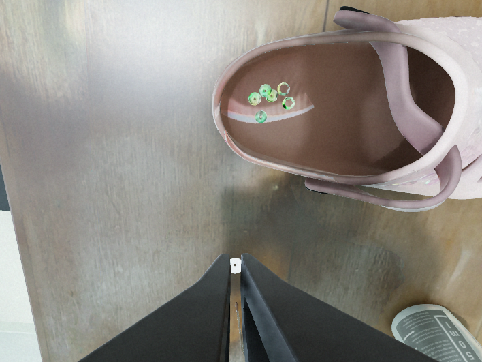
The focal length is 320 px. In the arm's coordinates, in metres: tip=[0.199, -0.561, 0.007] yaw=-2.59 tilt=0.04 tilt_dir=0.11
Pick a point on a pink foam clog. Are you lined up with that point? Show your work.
Pink foam clog: pixel (399, 82)
Spot straight below the gripper: (234, 186)
Error right in the picture ≈ 0.062 m
Error up in the picture ≈ 0.059 m
Picture right, in the arm's axes = (cos(yaw), sin(yaw)) = (cos(-2.59), sin(-2.59)) = (-0.852, -0.524)
Picture up, in the arm's axes = (-sin(yaw), cos(yaw)) = (0.524, -0.852)
Move = error right * picture right + error up * picture up = 0.062 * (-0.852, -0.524) + 0.059 * (0.524, -0.852) = (-0.022, -0.083) m
Target = tip + move = (0.199, -0.561) + (-0.022, -0.083) = (0.177, -0.644) m
Length of the move = sqrt((-0.022)^2 + (-0.083)^2) = 0.086 m
Lined up (within 0.02 m)? 0.086 >= 0.02, so no
